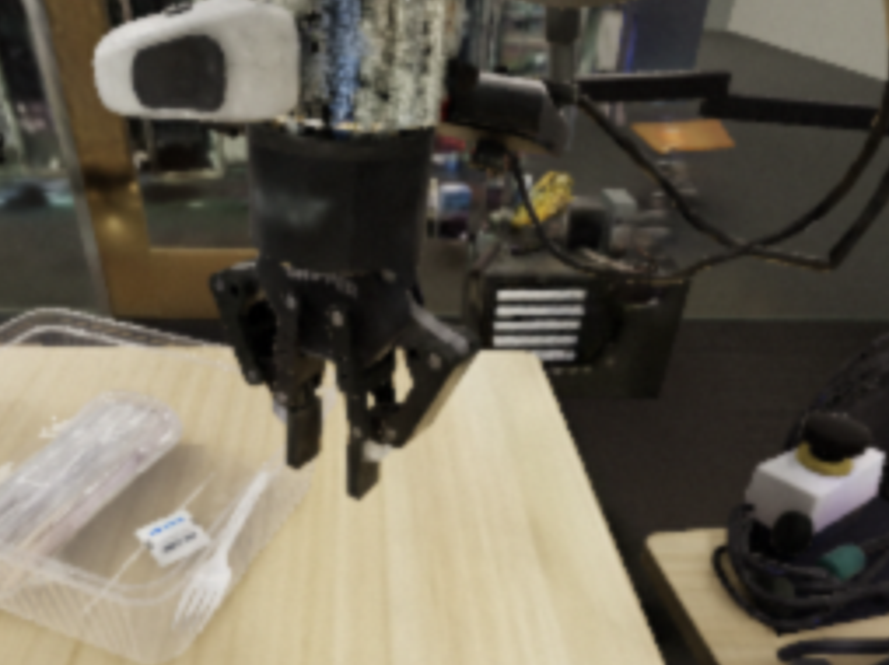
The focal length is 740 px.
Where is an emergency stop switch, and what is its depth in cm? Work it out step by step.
Position in the image: (838, 488)
Endpoints: (758, 542), (869, 430)
Size in the image = √((869 − 758)² + (542 − 430)²) = 158 px
Actual size ≈ 12.8 cm
Depth = focal length × actual size / size in the image = 740 × 12.8 / 158 = 59.9 cm
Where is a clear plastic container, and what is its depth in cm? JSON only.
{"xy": [211, 470], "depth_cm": 58.7}
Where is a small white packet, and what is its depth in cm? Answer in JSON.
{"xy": [169, 544], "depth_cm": 51.0}
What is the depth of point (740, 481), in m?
2.062
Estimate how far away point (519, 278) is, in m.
2.141
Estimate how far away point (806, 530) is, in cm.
59.8
